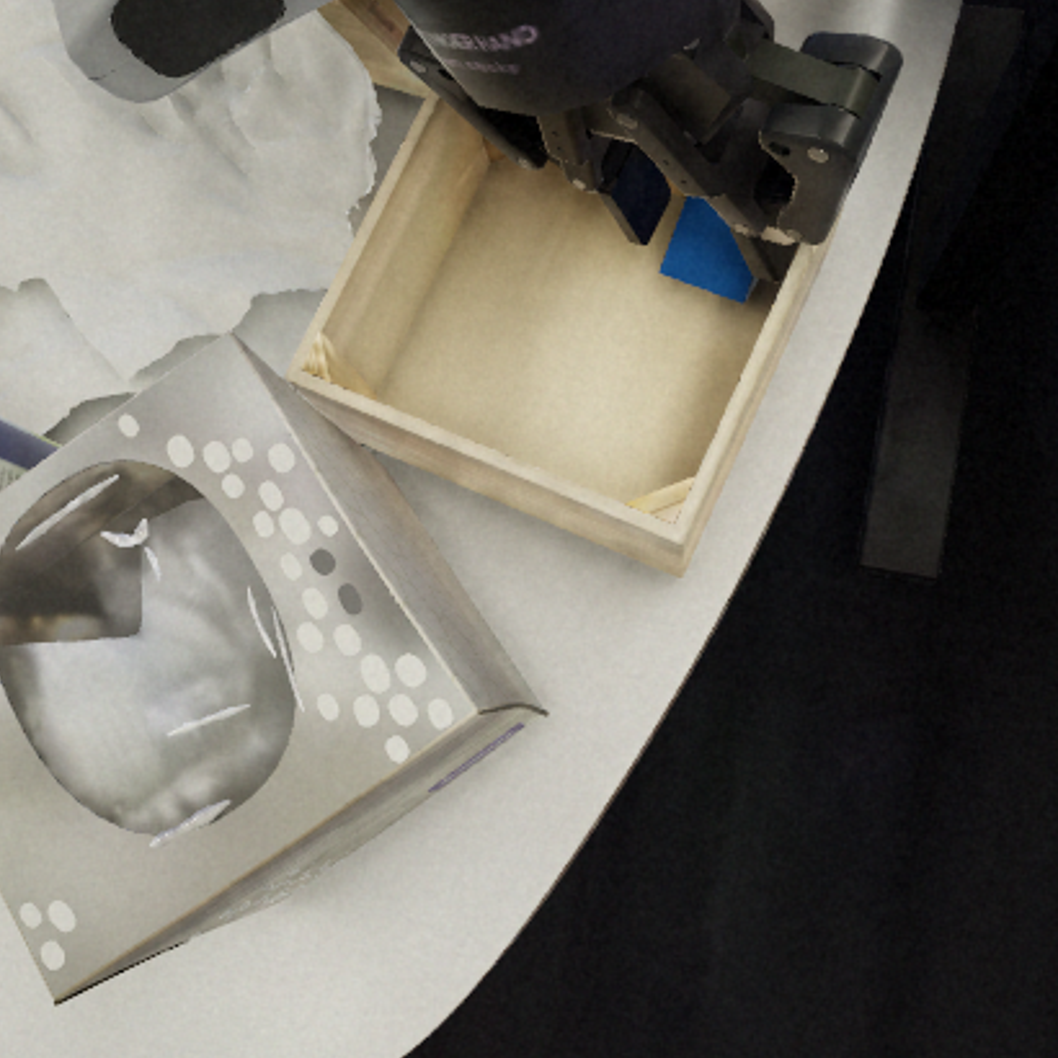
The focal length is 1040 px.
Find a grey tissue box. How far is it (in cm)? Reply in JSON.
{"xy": [107, 695], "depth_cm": 23.5}
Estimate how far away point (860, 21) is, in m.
0.38
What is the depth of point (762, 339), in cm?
29.7
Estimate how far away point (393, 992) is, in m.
0.34
